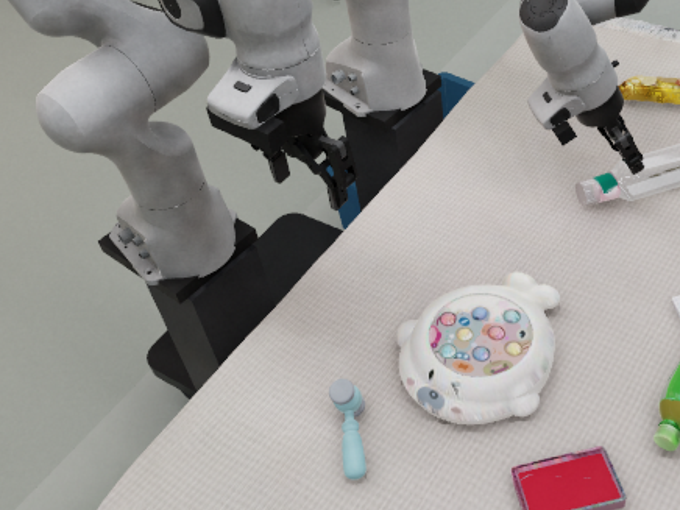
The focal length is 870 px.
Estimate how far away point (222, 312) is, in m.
1.426
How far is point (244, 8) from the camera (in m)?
0.832
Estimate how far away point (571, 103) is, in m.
1.223
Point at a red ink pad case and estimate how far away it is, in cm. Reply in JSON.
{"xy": [576, 487], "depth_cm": 105.4}
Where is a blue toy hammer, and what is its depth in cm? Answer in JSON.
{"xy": [351, 439], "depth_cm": 111.4}
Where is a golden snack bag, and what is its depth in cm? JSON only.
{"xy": [669, 89], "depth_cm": 157.6}
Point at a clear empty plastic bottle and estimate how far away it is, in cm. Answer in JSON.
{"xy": [644, 183], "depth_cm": 139.4}
